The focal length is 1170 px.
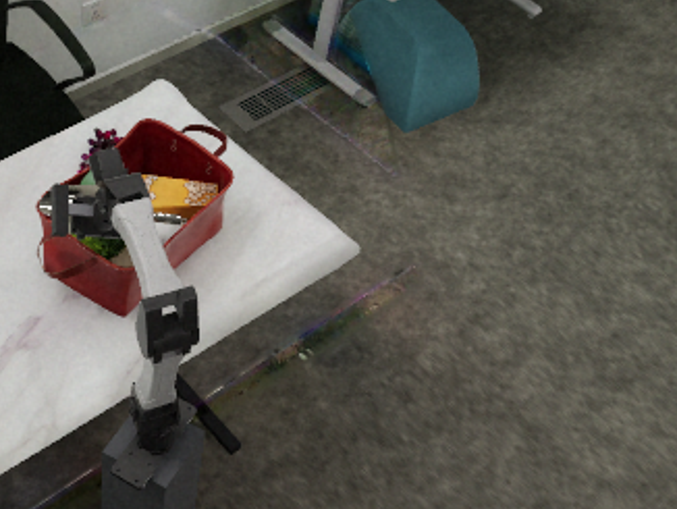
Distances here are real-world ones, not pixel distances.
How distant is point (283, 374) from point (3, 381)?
1.10 m

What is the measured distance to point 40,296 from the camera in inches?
94.80

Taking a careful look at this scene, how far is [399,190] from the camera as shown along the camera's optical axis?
3.76 m

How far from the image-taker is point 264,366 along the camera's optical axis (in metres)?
3.25

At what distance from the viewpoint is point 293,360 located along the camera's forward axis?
328.3 centimetres

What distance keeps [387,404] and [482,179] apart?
955 mm

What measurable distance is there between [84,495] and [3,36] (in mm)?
1229

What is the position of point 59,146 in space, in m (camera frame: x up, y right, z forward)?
(0.250, -0.647, 2.677)

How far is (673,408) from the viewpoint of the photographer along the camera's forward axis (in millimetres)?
3386

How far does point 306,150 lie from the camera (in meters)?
3.81

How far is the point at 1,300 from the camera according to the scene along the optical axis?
238.6 cm

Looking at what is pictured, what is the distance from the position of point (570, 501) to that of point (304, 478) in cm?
70.3

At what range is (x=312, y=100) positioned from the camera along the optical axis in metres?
3.96

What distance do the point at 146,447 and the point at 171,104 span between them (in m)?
0.95

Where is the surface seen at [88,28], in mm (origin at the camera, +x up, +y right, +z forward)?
(712, -788, 3614)

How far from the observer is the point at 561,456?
10.586ft

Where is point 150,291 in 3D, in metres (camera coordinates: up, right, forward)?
(-0.059, -0.302, 1.879)
